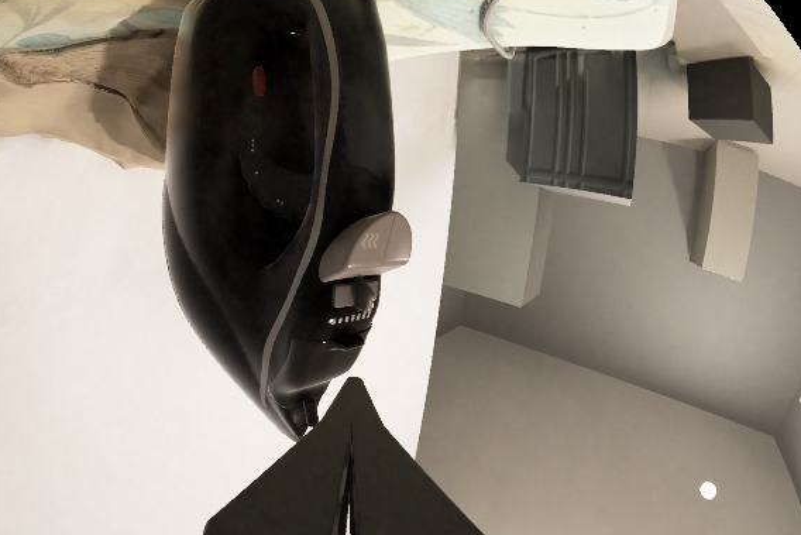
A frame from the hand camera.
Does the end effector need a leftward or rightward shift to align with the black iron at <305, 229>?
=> Left.
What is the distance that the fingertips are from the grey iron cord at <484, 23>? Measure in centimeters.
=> 25.1 centimeters.
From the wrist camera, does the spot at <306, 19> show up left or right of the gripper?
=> Left.
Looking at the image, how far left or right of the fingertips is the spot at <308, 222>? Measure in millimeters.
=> 20 millimeters to the left.
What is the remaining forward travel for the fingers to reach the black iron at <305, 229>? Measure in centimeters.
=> 5.0 centimeters.
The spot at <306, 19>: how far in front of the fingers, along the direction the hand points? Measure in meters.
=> 0.084 meters.
